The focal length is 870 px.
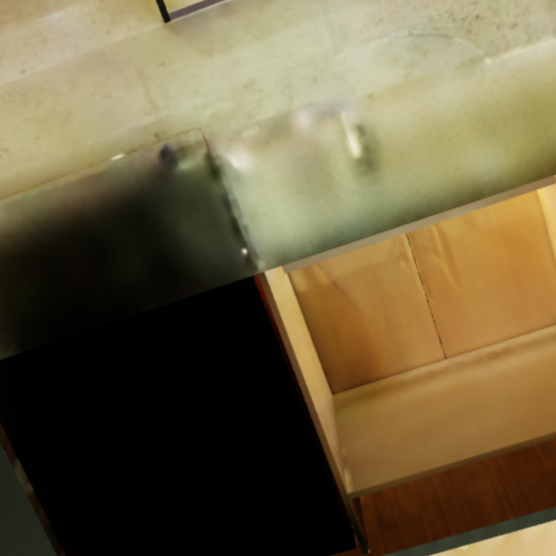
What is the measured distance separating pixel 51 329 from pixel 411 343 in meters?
1.178

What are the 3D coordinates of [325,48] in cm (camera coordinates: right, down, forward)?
(10.7, -50.9, 192.3)

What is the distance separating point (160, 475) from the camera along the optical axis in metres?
2.314

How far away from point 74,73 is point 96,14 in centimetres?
14.0

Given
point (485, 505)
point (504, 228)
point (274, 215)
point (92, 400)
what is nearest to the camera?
point (274, 215)

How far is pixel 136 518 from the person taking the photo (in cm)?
235.9

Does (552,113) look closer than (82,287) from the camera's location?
Yes

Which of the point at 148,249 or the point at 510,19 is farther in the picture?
the point at 148,249

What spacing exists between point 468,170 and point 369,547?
42.79 inches

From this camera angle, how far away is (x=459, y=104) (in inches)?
77.51

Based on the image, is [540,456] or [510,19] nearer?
[510,19]

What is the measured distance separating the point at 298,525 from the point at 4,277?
1.018 metres

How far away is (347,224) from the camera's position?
206.2 centimetres

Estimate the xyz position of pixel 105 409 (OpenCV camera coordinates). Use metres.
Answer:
(-0.446, 0.339, 2.247)

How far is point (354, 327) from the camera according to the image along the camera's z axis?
2.768m

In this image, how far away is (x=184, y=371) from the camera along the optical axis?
7.259 feet

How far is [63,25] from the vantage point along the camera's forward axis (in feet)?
6.224

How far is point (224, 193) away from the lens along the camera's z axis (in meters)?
2.032

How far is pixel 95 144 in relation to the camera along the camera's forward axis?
1989 millimetres

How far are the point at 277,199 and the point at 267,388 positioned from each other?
1.659ft

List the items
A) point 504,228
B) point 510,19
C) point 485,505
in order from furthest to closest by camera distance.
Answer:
1. point 504,228
2. point 485,505
3. point 510,19

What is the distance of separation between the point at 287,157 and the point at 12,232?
681mm

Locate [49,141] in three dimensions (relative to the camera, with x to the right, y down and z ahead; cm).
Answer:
(-52.7, -31.5, 198.5)
